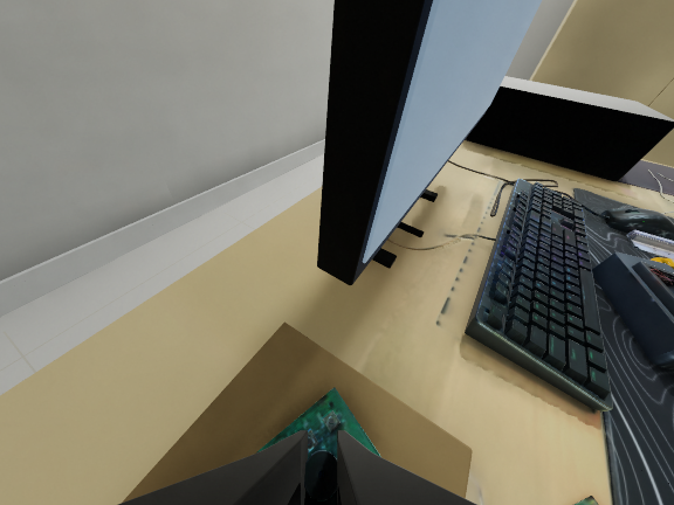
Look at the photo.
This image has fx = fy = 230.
Prompt: Range to the silver finned heatsink plate at (661, 247)? In meters, please.
Response: 0.420

Prompt: Give me the range from the camera to the grey enclosure at (650, 297). In meters, please.
Response: 0.279

Prompt: Can you tell how far the monitor at (389, 128) is from the camera? In meters, please.
Response: 0.074

